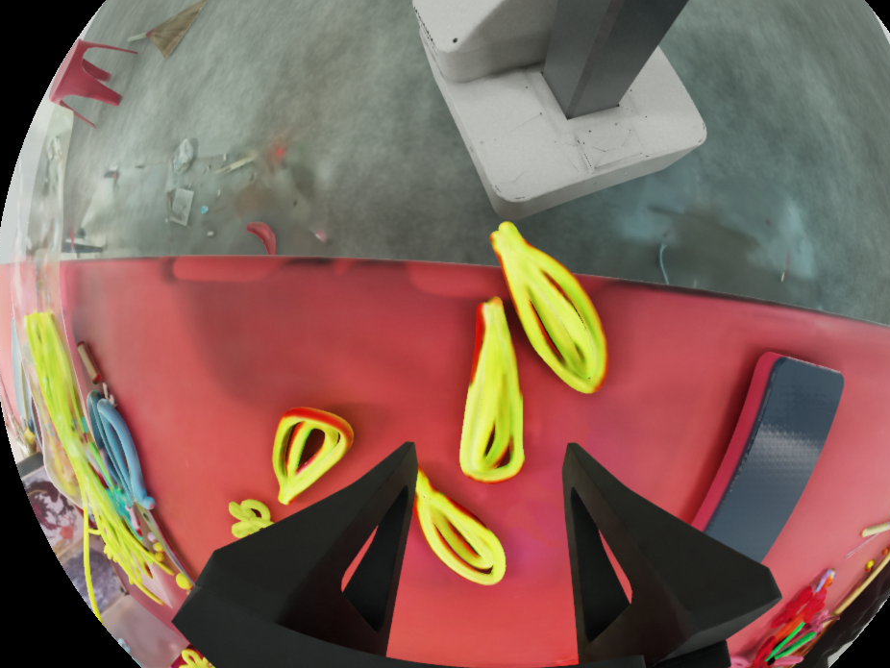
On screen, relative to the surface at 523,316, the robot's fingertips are lower.
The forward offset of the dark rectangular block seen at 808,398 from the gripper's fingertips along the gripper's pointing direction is 0.6 inches.
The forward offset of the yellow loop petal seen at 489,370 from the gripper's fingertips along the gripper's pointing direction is 1.1 inches.
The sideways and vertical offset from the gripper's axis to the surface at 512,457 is 0.4 inches to the right and 0.8 inches down.
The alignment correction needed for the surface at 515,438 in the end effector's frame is 0.4 inches to the right and 0.4 inches down.
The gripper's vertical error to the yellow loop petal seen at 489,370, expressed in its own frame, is 0.7 inches up.
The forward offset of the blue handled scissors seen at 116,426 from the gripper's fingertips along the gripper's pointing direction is 0.3 inches.
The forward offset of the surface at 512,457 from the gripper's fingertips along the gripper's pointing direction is 0.8 inches.
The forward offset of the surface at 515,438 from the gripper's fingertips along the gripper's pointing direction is 0.9 inches.
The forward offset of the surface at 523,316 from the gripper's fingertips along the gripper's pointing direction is 1.4 inches.
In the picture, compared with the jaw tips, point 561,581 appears lower.
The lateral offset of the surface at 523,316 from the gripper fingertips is 0.4 inches to the right.
